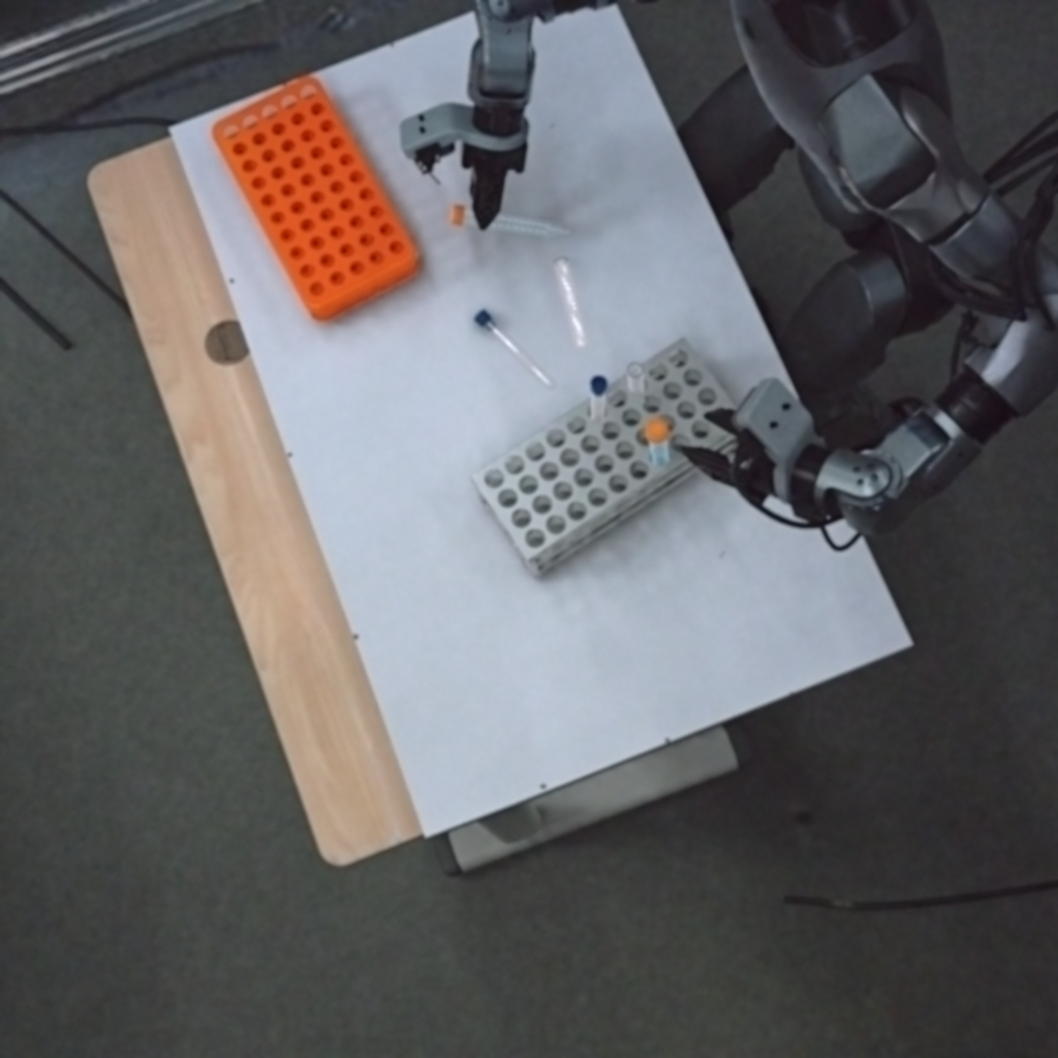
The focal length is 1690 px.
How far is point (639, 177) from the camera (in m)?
1.73
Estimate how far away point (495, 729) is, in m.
1.60
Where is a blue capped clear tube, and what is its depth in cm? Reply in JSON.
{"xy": [522, 360], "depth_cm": 168.1}
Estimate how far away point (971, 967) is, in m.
2.15
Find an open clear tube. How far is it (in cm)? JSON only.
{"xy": [577, 332], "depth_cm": 168.1}
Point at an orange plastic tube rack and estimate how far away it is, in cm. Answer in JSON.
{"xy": [340, 221], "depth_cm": 169.2}
